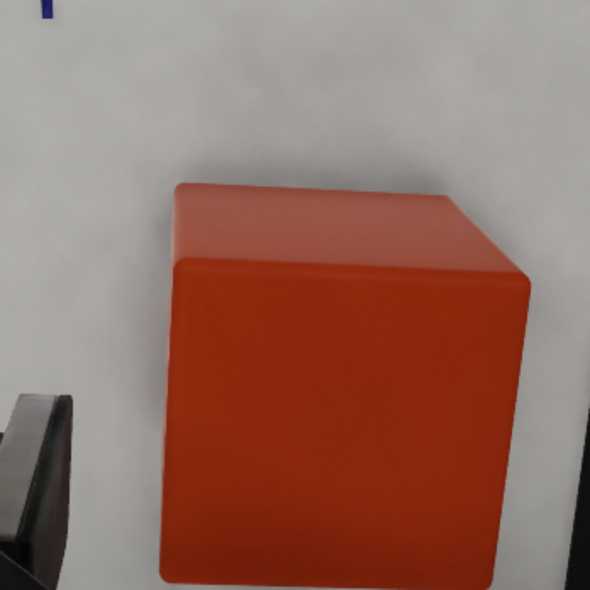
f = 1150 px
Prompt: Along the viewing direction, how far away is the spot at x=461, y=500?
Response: 7 in

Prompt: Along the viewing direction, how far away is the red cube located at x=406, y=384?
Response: 6 in

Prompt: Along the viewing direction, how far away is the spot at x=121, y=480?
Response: 9 in

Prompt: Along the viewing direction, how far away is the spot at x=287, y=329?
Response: 6 in

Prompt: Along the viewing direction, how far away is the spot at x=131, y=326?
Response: 8 in

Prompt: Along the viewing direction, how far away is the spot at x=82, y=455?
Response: 9 in

